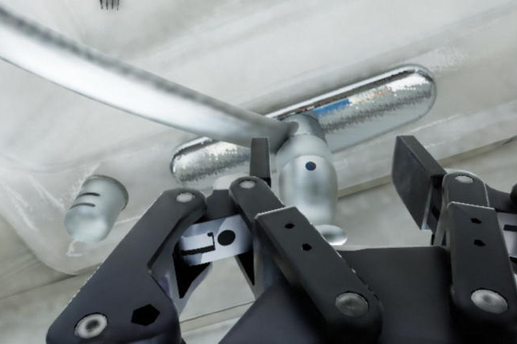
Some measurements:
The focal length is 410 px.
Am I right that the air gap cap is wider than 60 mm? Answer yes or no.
No
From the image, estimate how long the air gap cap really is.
Around 67 mm
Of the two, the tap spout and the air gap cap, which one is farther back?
The air gap cap
